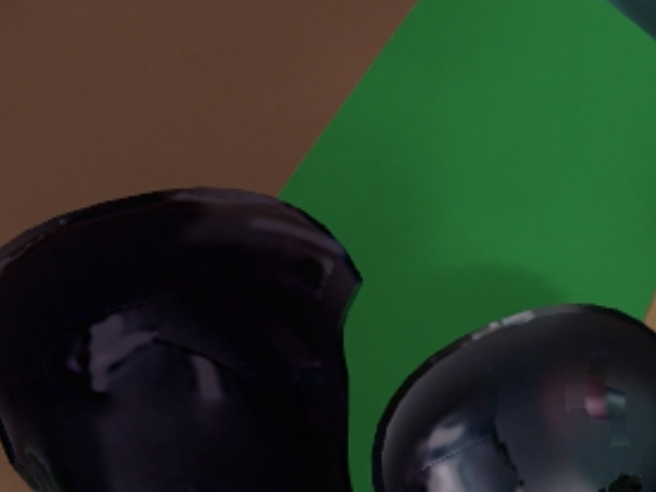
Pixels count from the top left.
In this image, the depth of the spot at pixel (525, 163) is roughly 18.6 cm.
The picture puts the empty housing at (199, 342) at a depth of 15.8 cm.
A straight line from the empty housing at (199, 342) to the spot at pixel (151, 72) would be 6.6 cm long.
